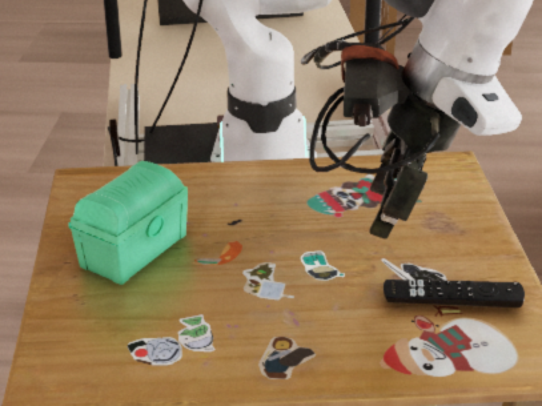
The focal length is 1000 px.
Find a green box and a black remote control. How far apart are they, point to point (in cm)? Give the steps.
Green box: at (139, 209), depth ~ 118.5 cm
Black remote control: at (501, 290), depth ~ 112.8 cm
Difference in the image plane ~ 42.2 cm
Depth difference = 118.5 - 112.8 = 5.7 cm
Total distance = sqrt(difference in the image plane**2 + depth difference**2) = sqrt(42.2**2 + 5.7**2) = 42.6 cm
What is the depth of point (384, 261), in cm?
121.6
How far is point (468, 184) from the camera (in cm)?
136.5
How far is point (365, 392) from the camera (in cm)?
101.8
